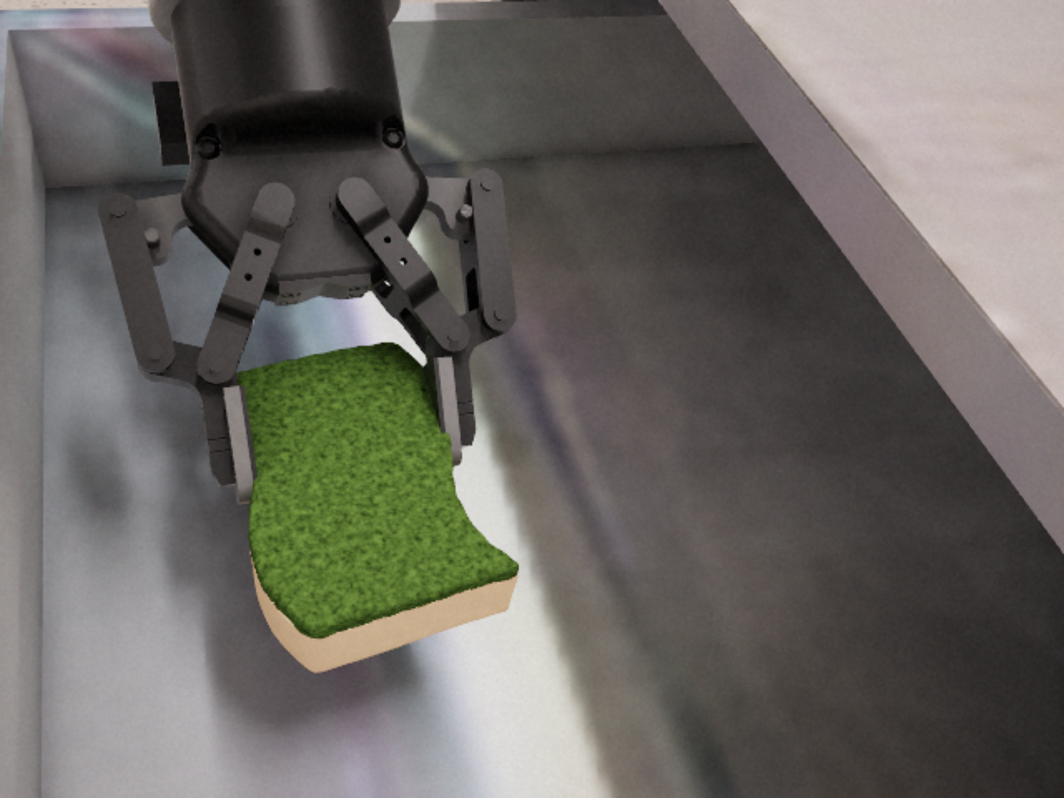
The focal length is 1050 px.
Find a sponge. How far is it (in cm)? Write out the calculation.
Position in the image: (353, 541)
Endpoints: (247, 533), (453, 464)
Size in pixels = √((453 - 247)² + (533 - 464)²) = 217 px
True size ≈ 7.0 cm
Depth = focal length × true size / size in pixels = 1050 × 7.0 / 217 = 33.9 cm
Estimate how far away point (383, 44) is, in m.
0.362
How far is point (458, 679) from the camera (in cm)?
38.4
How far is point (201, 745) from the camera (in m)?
0.354
